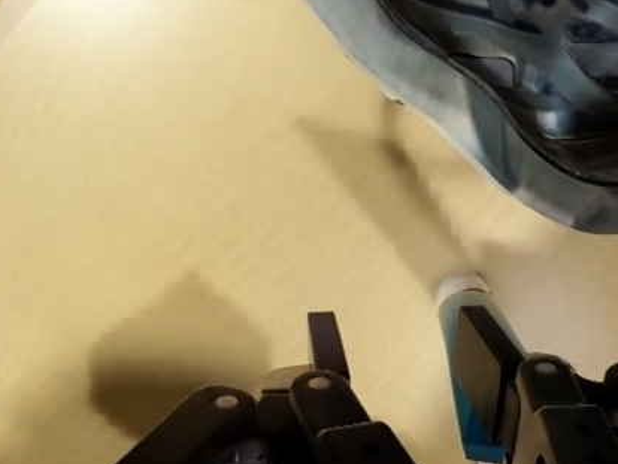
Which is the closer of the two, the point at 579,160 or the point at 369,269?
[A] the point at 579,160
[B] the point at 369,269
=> A
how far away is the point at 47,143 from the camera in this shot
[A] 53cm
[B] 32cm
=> B
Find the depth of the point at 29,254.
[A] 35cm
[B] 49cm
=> A
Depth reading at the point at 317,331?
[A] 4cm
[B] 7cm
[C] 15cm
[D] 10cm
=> C
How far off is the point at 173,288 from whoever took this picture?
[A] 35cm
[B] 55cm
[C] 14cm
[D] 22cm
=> A
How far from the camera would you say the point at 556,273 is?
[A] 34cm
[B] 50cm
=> A
